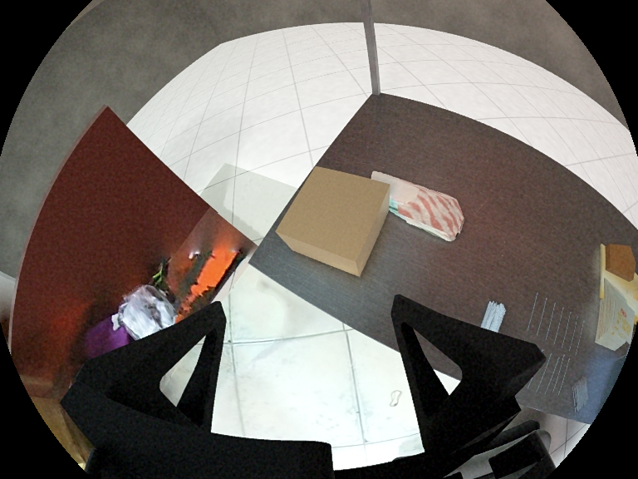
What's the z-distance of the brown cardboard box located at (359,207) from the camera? 501 mm.
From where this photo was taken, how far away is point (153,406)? 41 mm.
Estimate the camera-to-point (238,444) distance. 27 mm.
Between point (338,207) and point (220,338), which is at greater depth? Point (338,207).
